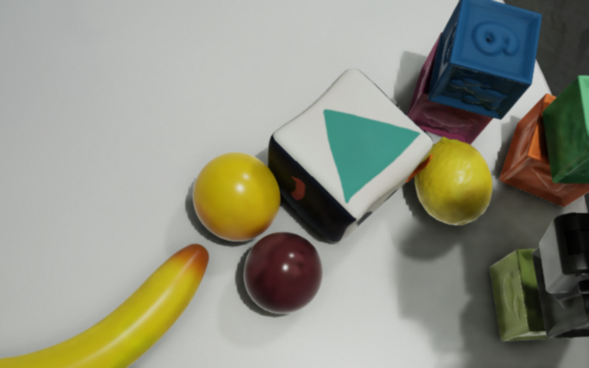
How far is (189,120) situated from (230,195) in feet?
0.326

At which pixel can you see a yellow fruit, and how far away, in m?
[468,177], 0.485 m

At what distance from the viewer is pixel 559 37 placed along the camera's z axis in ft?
4.868

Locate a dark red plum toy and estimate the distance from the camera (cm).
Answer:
(296, 277), 45.7 cm

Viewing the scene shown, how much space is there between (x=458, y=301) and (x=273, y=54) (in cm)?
23.5

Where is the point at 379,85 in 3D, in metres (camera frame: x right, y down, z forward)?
(0.067, -0.078, 0.562)

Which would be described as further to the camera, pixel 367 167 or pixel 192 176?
pixel 192 176

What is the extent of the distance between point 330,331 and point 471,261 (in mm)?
117

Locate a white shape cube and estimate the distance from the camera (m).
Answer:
(342,174), 0.448 m

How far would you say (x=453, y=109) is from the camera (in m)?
0.515

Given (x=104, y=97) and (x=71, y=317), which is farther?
(x=104, y=97)

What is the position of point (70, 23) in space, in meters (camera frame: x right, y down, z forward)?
(-0.174, -0.125, 0.555)

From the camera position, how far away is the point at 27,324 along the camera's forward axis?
0.477m

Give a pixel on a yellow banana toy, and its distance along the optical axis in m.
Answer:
[120, 346], 0.446 m

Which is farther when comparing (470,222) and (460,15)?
(470,222)

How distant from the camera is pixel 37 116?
1.729 ft

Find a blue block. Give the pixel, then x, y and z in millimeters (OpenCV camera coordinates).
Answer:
(468,56), at (111, -82, 457)

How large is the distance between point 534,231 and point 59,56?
38.3 centimetres

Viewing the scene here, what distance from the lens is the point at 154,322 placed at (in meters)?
0.454

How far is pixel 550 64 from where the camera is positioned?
1.460 meters

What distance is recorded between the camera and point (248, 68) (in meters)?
0.557

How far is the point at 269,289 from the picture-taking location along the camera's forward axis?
45.7cm
